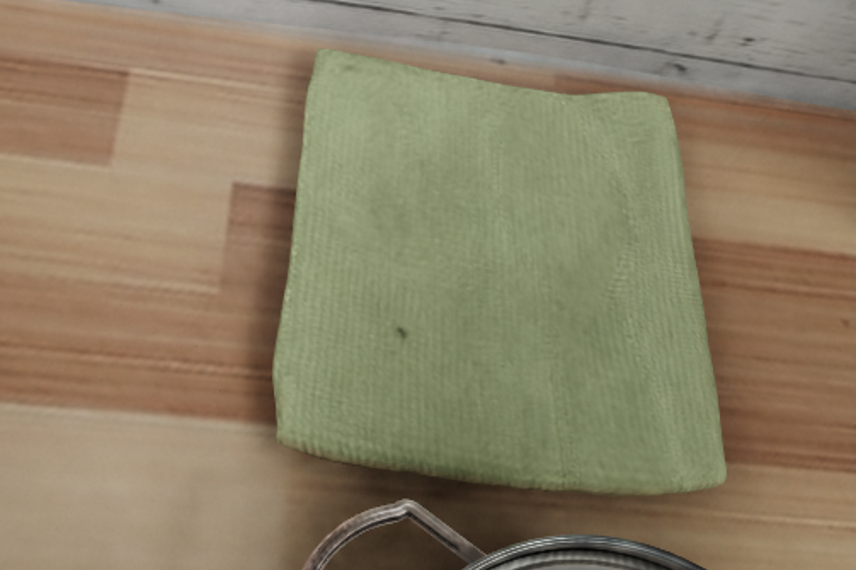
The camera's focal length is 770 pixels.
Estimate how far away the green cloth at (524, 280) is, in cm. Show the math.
Real span ≈ 10.4 cm
Edges: (291, 252), (702, 303)
Span in pixels = √((702 - 291)² + (303 - 252)²) = 414 px
Distance = focal length · real span / span in pixels = 770 · 10.4 / 414 = 19.3 cm
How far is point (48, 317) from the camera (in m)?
0.177
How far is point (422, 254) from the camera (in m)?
0.189
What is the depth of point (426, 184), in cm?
19.6
